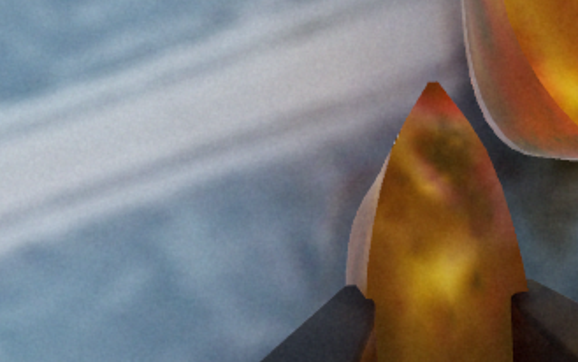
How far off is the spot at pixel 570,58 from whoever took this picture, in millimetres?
97
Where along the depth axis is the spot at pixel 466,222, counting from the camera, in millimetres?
98
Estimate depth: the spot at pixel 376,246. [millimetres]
100
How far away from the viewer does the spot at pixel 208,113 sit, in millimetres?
128
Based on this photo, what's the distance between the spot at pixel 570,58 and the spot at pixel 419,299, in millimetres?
34
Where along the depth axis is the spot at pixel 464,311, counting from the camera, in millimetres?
98
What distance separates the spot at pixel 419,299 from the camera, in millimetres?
99
